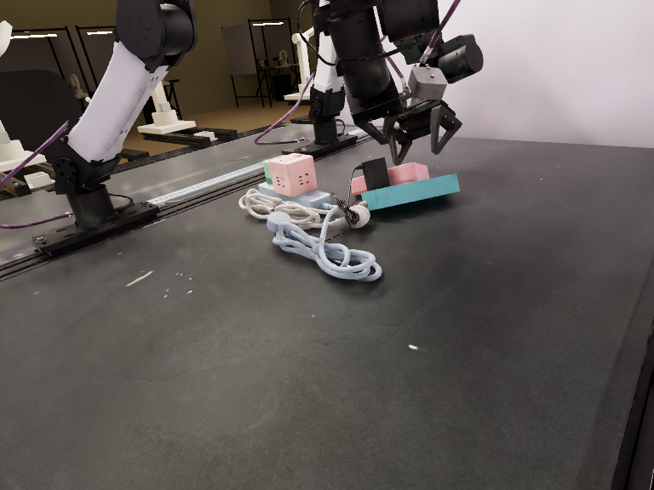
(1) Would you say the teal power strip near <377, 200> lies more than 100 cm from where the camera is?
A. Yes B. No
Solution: B
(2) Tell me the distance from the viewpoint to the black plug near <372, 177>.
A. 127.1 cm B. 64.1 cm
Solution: B
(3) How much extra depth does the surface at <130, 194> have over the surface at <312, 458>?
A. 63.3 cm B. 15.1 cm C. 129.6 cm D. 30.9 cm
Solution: A
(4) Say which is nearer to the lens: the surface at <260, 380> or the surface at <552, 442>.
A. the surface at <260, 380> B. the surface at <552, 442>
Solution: B
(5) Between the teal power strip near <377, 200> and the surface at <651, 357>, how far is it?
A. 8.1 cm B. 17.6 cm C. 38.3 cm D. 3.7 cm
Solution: C
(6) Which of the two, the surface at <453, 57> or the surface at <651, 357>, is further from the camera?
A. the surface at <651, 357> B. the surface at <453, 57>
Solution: B
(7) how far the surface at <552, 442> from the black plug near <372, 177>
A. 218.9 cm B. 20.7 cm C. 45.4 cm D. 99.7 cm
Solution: C
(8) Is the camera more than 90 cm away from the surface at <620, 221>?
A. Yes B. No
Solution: B
